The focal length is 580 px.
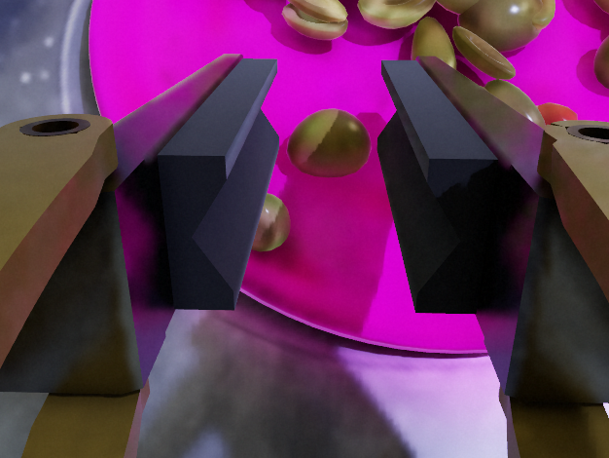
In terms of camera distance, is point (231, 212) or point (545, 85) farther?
point (545, 85)

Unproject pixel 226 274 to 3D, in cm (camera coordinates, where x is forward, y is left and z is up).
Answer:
(7.1, 1.0, -0.6)

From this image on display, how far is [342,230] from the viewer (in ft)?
0.418

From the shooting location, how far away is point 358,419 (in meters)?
0.114

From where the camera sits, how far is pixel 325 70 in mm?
147

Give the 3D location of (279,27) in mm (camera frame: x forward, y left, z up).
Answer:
(153, 7, 53)

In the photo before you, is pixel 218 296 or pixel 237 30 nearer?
pixel 218 296

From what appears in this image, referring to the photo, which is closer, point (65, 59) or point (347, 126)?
point (347, 126)

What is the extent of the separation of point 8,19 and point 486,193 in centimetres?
15.0

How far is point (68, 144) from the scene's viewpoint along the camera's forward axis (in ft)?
0.159

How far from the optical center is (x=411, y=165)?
98mm

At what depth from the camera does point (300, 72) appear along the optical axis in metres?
0.146

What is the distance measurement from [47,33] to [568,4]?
142 mm

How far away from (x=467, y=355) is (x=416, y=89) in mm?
56

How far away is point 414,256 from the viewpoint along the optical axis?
76mm

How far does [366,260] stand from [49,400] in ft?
0.243

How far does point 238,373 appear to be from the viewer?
118 mm
